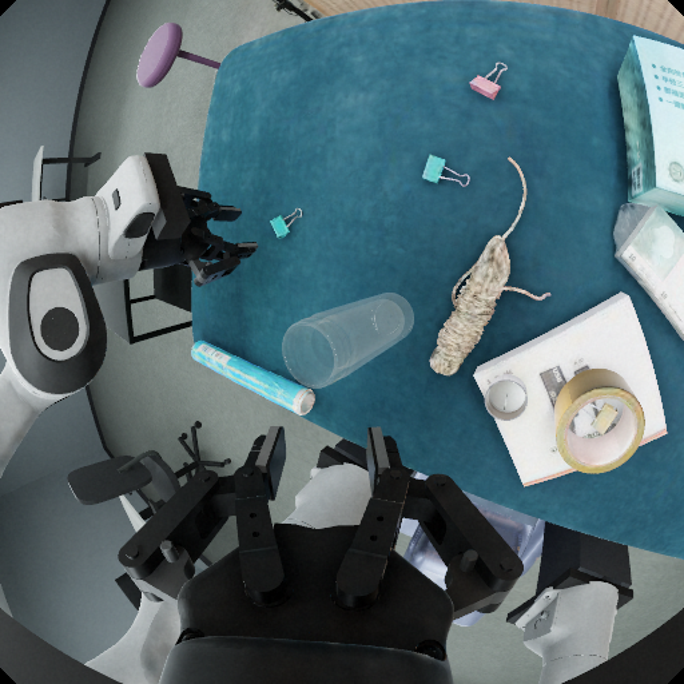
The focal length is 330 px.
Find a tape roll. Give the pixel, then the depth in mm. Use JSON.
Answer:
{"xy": [613, 453], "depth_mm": 245}

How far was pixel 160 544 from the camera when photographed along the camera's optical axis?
84 mm

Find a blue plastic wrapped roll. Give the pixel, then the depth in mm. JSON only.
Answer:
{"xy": [266, 388], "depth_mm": 539}

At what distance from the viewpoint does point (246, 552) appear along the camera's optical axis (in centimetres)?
8.0

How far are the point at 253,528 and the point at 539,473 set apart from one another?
388 millimetres

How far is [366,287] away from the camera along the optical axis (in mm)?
442

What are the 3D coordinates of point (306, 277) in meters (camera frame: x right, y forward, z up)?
(-0.054, 0.491, 0.100)

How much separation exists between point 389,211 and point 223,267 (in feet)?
0.72

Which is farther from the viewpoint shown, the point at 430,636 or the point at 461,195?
the point at 461,195

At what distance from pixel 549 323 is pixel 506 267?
8.6 cm

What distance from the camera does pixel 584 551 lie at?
0.38 m

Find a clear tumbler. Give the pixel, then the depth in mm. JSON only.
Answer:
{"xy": [335, 349], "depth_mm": 266}

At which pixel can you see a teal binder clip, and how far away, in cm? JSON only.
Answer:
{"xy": [436, 163], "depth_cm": 33.7}

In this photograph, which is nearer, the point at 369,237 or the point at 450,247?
the point at 450,247

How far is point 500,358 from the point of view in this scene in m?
0.35

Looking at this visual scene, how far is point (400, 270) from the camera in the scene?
0.41m

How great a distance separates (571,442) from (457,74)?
45.7 cm

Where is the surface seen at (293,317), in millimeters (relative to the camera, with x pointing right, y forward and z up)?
(-80, 526, 40)

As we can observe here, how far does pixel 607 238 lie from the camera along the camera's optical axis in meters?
0.26

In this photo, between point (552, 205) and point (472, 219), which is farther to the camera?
point (472, 219)

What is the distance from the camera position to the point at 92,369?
0.667 feet
